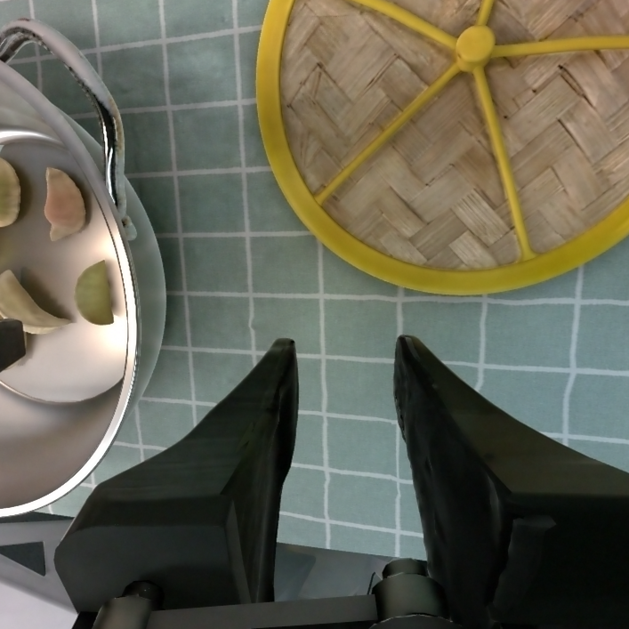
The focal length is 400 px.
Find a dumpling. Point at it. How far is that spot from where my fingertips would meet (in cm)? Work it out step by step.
Where the fingertips would meet: pixel (350, 362), depth ≈ 11.9 cm
Dumpling: pixel (62, 190), depth ≈ 26.3 cm
Ahead = object depth - fingertip depth = 26.3 - 11.9 = 14.4 cm
Right of the fingertips ≈ -17.9 cm
Down from the fingertips ≈ -8.6 cm
Total distance = √(ahead² + right² + down²) = √(14.4² + (-17.9)² + (-8.6)²) = 24.5 cm
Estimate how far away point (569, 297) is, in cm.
21.7
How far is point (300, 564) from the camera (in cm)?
47.5
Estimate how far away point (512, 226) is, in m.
0.199
